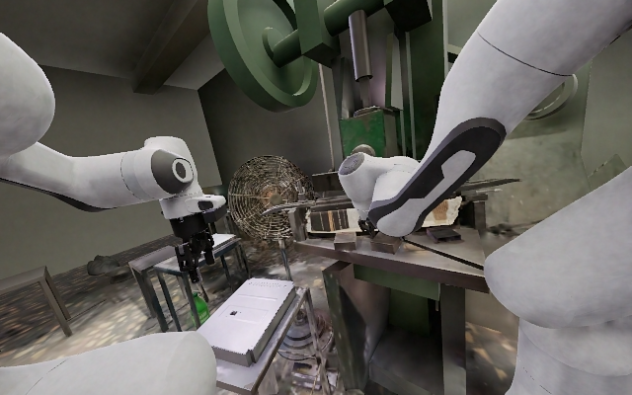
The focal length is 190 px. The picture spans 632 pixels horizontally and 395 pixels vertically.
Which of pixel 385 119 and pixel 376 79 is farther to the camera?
pixel 376 79

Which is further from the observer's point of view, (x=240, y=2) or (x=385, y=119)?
(x=240, y=2)

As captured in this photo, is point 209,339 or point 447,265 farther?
point 209,339

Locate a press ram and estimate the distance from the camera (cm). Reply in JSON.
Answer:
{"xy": [368, 128], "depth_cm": 62.1}

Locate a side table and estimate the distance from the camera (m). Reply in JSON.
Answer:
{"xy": [165, 268], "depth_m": 1.169}

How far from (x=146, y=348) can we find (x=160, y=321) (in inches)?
74.31

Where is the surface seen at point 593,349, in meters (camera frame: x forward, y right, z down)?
(0.255, 0.367, 0.200)

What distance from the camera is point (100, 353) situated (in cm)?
19.0

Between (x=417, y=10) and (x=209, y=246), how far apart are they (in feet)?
2.909

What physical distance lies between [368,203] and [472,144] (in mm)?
264

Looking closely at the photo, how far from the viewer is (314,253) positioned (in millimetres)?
757

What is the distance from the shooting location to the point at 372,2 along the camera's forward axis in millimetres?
564

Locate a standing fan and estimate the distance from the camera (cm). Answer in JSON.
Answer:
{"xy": [267, 196], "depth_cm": 117.4}

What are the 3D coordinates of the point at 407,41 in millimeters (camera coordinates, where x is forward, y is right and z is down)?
(667, 315, -536)

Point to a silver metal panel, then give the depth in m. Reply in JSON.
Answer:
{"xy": [237, 334], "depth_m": 0.597}

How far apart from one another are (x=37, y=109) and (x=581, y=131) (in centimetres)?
157.7

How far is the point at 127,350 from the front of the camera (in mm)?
186

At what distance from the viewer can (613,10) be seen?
0.500ft

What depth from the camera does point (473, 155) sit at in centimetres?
24.0

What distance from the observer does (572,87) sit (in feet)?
2.112

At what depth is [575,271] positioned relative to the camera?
208mm
